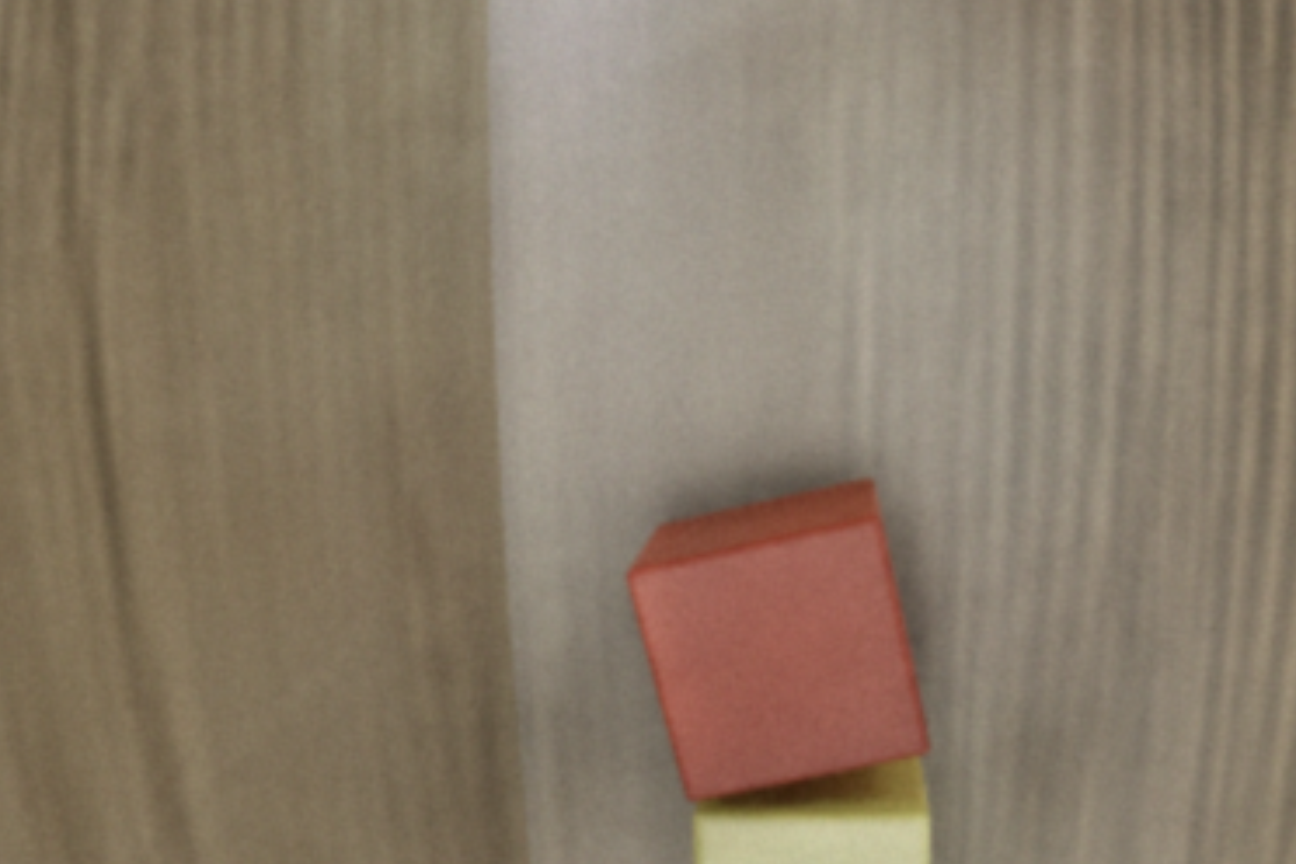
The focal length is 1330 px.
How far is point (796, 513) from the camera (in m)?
0.158
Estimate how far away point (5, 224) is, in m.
0.164
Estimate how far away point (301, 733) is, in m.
0.184
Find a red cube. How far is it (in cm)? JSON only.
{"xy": [813, 628], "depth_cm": 14.9}
